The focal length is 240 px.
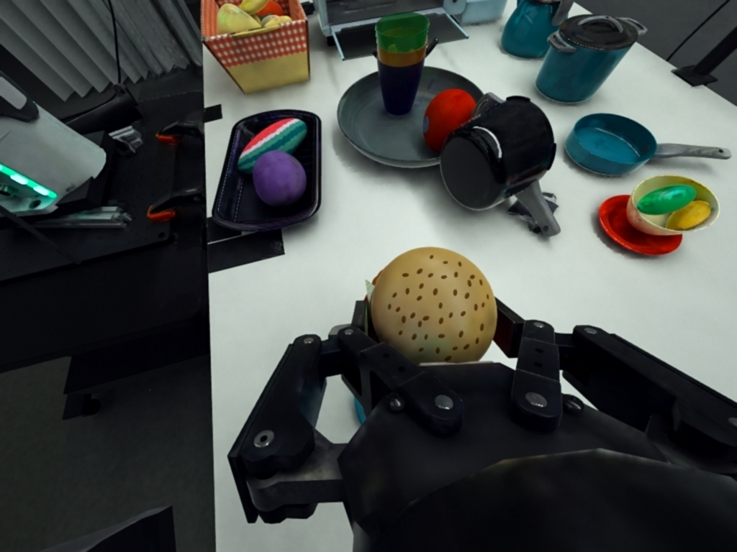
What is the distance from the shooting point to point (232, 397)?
26.8 centimetres

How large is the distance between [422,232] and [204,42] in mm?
491

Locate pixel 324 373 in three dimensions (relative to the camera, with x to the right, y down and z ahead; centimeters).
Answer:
(-2.1, 4.6, 11.4)

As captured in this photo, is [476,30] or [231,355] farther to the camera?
[476,30]

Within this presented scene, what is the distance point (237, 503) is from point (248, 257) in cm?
26.9

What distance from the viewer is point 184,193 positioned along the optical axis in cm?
39.7

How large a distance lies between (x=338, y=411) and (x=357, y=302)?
165 millimetres

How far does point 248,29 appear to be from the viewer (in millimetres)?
418

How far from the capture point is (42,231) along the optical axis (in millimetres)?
427

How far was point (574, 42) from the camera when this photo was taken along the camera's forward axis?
381 millimetres

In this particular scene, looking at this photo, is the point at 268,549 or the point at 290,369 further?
the point at 268,549

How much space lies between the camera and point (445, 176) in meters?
0.35

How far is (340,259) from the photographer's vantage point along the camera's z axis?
0.34 metres

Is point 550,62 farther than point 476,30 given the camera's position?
No

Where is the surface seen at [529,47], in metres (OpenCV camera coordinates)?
(0.326, -0.464, 0.495)

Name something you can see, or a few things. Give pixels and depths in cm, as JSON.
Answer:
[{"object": "green cup", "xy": [409, 31], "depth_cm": 38.2}, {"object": "black pot", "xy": [495, 167], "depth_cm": 26.9}, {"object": "purple toy fruit", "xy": [283, 182], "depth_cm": 32.4}, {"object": "teal pot", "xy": [558, 80], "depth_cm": 42.3}, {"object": "teal frying pan", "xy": [617, 141], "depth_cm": 39.9}]

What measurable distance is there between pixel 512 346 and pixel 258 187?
1.124 feet

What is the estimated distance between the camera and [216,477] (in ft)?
0.79
